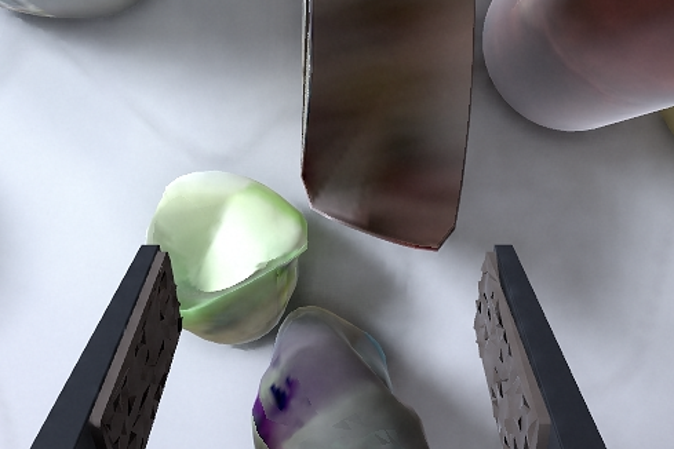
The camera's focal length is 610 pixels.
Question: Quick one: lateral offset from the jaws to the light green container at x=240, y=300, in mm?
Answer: 39mm to the left

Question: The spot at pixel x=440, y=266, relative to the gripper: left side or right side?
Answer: right

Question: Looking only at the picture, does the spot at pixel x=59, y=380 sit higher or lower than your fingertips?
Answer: lower

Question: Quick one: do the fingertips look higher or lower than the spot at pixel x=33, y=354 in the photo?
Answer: higher

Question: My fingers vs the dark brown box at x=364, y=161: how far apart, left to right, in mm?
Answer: 9mm to the right

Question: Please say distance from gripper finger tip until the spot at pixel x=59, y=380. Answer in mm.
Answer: 191mm

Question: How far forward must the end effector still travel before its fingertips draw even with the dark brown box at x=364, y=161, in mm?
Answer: 34mm

